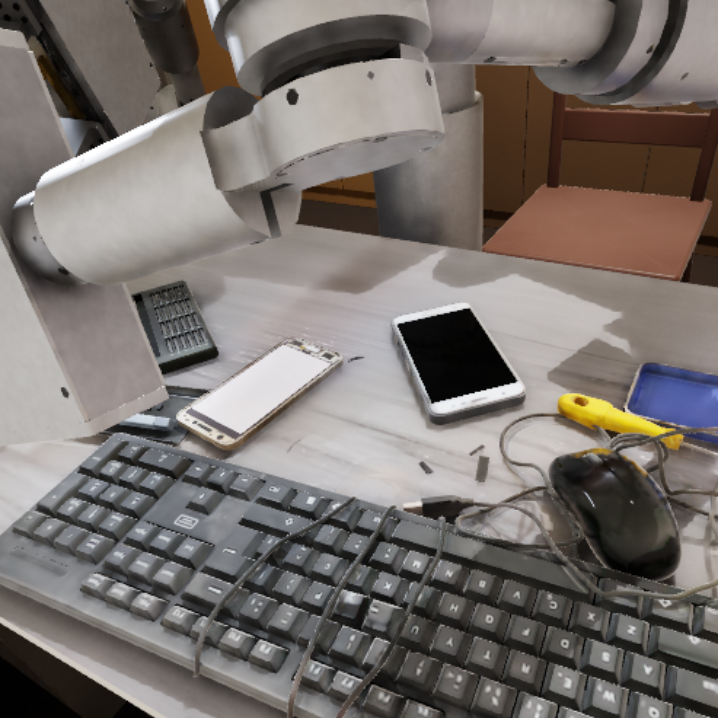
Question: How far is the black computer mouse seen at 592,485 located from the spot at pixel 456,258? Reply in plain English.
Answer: I get 38.6 centimeters.

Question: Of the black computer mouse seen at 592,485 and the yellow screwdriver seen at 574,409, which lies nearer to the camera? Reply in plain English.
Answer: Pretty sure it's the black computer mouse.

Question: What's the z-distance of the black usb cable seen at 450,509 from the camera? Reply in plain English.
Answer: Close to 36.2 centimeters.

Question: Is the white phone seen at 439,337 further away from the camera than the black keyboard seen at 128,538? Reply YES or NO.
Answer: YES.

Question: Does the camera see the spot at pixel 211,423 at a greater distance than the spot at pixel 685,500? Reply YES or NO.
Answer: YES.

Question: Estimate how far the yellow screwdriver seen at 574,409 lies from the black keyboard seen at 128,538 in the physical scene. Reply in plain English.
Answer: About 31.1 centimeters.

